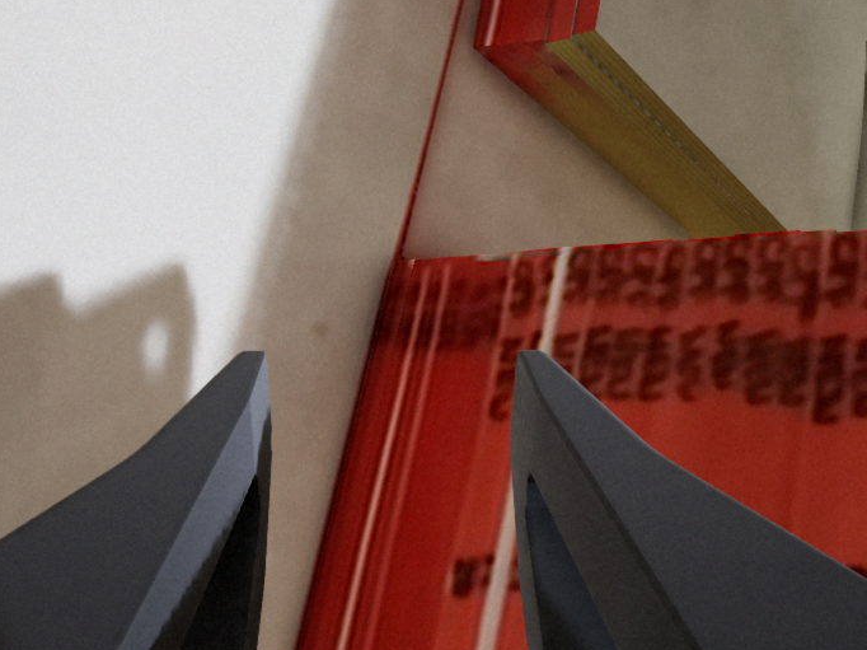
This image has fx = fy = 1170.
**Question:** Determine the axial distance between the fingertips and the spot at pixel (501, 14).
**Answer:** 23.1 centimetres.

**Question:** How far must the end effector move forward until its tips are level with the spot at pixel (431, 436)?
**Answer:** 11.1 centimetres.

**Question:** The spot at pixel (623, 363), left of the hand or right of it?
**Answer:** Right.

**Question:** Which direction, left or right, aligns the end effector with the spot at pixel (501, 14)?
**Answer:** Right.

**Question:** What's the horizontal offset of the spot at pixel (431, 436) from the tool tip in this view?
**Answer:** Right: 1.1 centimetres.

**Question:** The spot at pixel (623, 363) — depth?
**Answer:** 26.3 centimetres.

